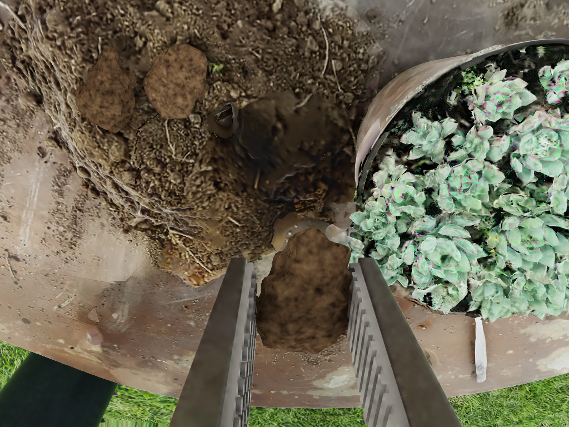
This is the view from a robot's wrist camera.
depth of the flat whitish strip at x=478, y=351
The camera is 14.7 inches from the flat whitish strip at x=478, y=351.
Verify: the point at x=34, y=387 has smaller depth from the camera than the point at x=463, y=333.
no
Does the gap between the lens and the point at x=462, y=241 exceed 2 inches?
yes
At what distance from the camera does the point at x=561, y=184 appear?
About 5.2 inches from the camera.
